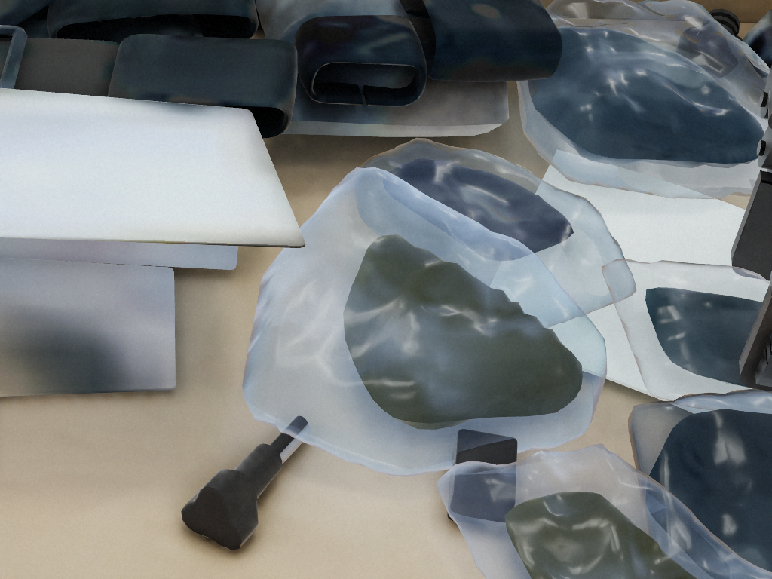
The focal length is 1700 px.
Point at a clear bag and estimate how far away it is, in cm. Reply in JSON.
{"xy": [372, 374], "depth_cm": 48.7}
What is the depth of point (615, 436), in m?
0.524
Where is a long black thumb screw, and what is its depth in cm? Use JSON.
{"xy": [223, 514], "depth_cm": 46.0}
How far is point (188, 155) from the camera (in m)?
0.488
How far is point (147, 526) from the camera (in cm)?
47.0
